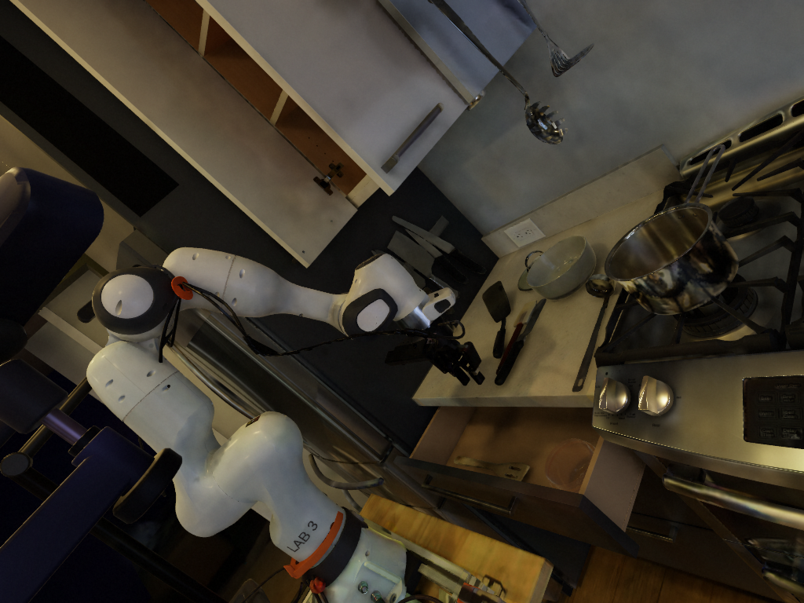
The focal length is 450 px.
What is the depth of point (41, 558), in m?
0.196
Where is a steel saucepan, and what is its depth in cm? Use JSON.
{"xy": [688, 271], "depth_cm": 67.1}
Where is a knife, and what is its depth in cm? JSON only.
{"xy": [509, 359], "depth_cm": 107.8}
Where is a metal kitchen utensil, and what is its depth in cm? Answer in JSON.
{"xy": [556, 48], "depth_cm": 93.8}
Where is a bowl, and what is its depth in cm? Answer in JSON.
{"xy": [567, 279], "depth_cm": 106.8}
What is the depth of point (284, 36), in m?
0.718
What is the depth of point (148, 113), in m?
1.075
